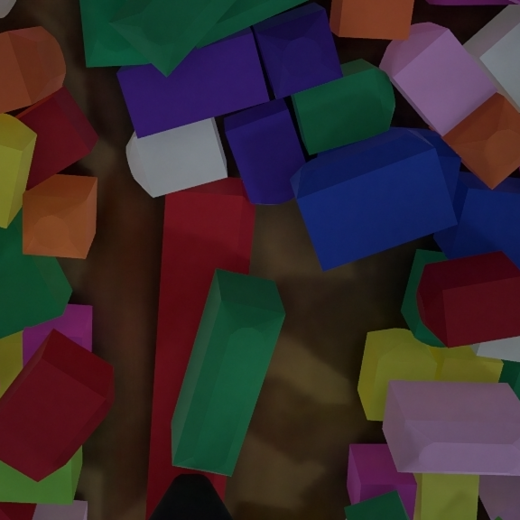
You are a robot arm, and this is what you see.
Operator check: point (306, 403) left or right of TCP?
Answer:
right
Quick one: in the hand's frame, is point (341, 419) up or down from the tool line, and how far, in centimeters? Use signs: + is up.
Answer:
1.0
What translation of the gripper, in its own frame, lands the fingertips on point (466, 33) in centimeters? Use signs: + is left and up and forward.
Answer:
[-3.4, 6.7, 0.9]
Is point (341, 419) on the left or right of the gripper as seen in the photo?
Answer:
right
